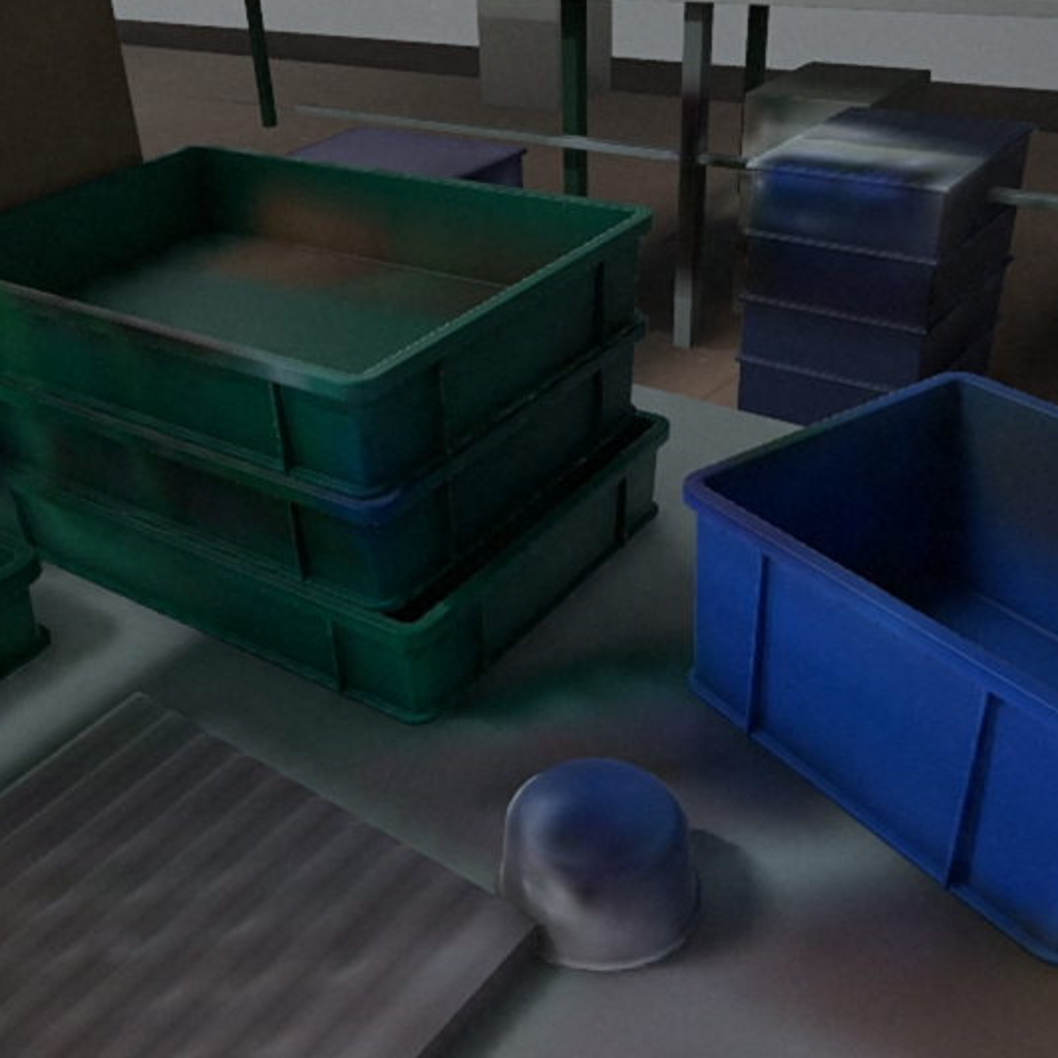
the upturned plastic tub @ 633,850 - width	3.0 in
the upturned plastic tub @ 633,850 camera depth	17.8 in
